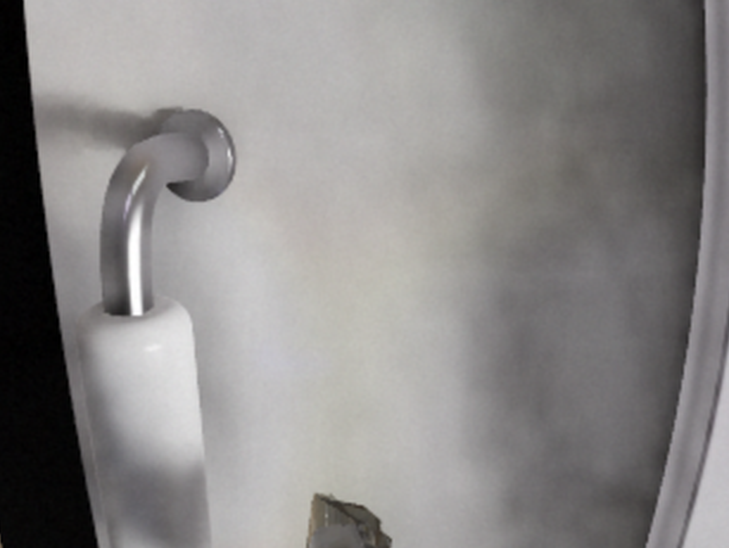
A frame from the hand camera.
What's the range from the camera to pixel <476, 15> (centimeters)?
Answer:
9.7 centimeters
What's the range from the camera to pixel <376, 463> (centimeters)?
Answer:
12.6 centimeters
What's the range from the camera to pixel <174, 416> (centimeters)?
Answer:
10.6 centimeters
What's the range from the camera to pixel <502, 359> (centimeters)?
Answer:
11.2 centimeters
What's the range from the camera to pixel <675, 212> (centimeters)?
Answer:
9.6 centimeters
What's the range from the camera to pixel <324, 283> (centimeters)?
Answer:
11.9 centimeters
